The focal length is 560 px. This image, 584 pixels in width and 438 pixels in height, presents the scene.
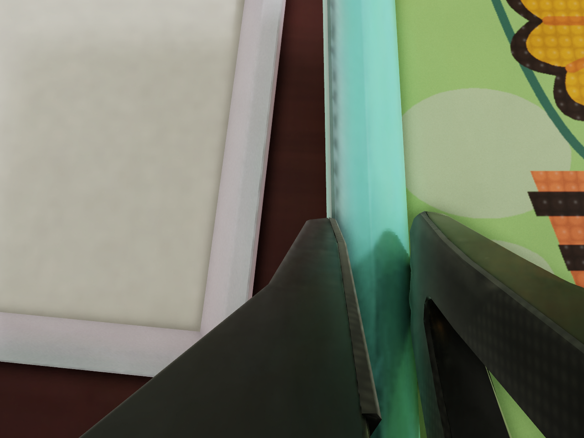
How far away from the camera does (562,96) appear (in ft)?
0.35

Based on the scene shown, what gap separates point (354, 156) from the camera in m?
0.09

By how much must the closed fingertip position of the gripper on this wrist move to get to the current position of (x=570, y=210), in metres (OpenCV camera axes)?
(0.037, -0.006, 0.007)

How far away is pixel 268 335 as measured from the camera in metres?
0.04

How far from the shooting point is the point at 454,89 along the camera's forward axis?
108mm

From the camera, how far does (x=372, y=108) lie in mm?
98

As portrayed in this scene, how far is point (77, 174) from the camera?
7.31 inches

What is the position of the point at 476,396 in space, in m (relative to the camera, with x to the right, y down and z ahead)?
(0.025, 0.025, 0.078)

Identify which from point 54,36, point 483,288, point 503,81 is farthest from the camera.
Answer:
point 54,36

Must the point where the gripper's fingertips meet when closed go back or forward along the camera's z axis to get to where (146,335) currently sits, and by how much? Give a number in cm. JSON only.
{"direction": "forward", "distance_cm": 7.3}

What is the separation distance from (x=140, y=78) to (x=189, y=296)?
3.07 inches

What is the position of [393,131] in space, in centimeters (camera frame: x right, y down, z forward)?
(1.8, -1.6, 10.2)

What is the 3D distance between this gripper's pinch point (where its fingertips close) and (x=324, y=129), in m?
0.10

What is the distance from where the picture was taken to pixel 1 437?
17.0 centimetres

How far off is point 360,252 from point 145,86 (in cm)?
13.0

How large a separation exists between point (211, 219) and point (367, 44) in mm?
95

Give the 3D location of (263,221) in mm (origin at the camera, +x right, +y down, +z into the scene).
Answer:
(-9, 1, 185)

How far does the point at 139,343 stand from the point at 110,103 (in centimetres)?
8.3

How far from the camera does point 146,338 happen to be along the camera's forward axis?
6.57 inches

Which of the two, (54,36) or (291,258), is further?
(54,36)

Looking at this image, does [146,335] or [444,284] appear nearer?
[444,284]

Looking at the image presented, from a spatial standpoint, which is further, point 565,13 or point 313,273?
point 565,13

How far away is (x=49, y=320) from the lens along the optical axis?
0.562 feet

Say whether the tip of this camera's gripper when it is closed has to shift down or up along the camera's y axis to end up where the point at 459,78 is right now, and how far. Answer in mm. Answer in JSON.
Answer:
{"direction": "up", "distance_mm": 32}

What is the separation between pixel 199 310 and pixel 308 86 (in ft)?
0.28

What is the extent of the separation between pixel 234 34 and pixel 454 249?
0.15 m

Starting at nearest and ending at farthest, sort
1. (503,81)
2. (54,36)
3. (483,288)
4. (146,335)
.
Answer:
(483,288), (503,81), (146,335), (54,36)
